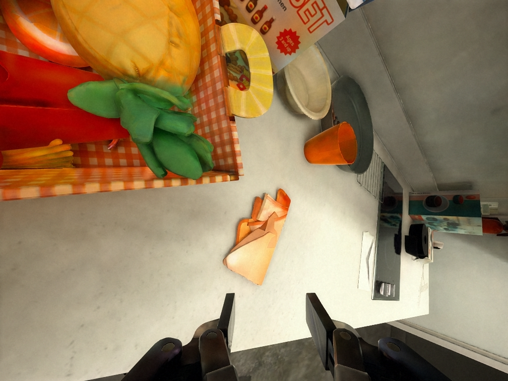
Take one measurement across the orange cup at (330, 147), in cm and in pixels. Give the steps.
True span ≈ 7.0 cm
Edges: (322, 131), (339, 164)
Apparent span = √((339 - 322)² + (164 - 131)²) = 37 px
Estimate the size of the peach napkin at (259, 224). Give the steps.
True span ≈ 13.0 cm
Edges: (241, 275), (270, 195)
Apparent span = √((270 - 241)² + (275 - 195)²) = 85 px
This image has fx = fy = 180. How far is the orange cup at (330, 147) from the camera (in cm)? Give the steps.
Depth = focal length × true span / apparent span = 180 × 7.0 / 37 = 34.1 cm
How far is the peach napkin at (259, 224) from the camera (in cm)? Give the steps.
Depth = focal length × true span / apparent span = 180 × 13.0 / 85 = 27.5 cm
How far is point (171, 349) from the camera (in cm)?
8.2
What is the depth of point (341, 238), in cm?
47.1
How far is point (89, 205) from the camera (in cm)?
16.9
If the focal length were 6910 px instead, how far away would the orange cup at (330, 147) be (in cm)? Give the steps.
Depth = focal length × true span / apparent span = 6910 × 7.0 / 37 = 1307.3 cm
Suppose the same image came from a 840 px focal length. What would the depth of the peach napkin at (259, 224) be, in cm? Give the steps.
Depth = focal length × true span / apparent span = 840 × 13.0 / 85 = 128.5 cm
